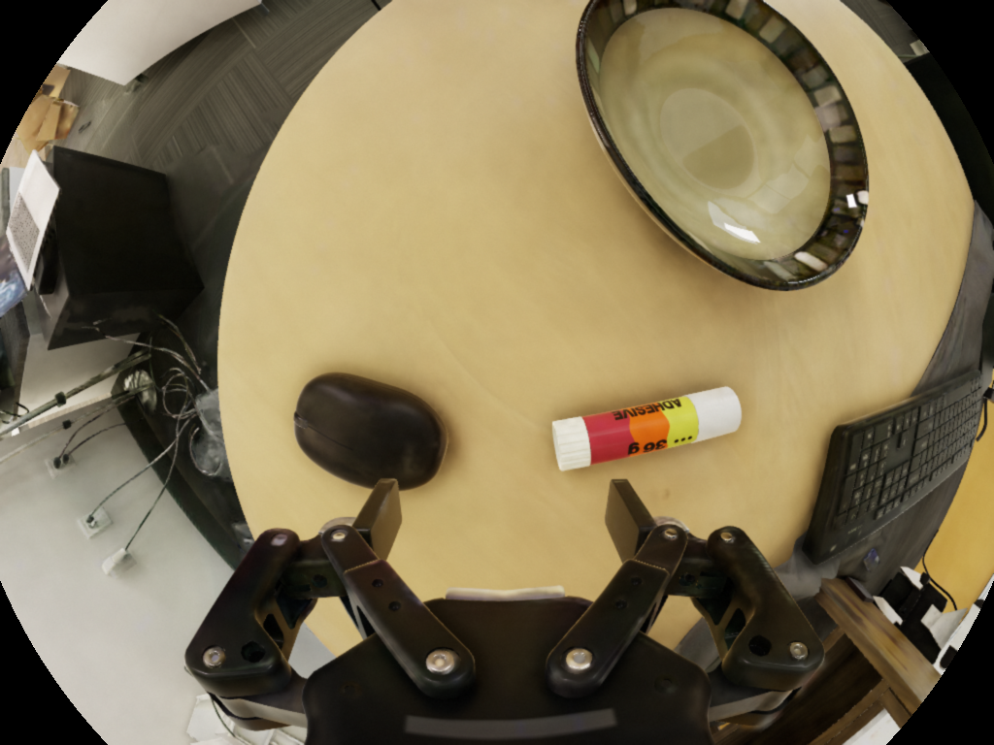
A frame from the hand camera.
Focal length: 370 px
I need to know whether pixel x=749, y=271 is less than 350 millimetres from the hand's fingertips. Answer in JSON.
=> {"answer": true}
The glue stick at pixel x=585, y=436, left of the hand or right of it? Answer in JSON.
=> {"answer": "right"}
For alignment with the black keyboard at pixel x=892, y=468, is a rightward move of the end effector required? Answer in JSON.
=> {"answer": true}
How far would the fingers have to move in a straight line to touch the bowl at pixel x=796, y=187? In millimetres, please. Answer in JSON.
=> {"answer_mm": 257}
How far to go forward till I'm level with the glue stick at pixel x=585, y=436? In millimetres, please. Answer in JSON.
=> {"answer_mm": 37}
